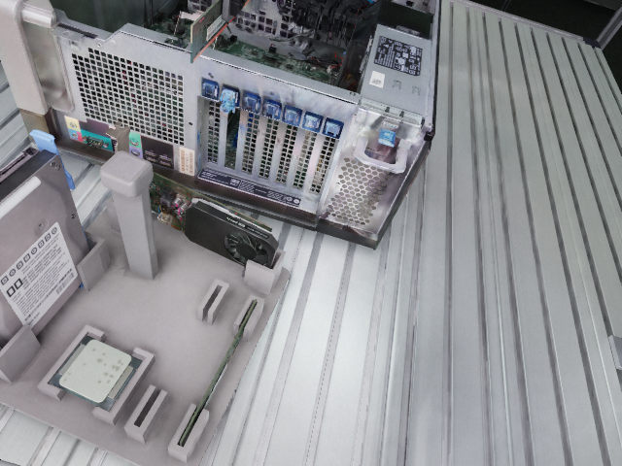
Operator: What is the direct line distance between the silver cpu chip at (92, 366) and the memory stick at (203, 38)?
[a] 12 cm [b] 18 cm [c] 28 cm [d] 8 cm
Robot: c
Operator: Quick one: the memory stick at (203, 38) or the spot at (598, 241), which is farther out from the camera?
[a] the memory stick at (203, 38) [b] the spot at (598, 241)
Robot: b
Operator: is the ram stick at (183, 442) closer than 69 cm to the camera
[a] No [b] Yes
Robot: b
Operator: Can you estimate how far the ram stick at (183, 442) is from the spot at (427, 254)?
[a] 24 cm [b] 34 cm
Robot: b
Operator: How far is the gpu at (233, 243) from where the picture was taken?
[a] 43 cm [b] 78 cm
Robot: a
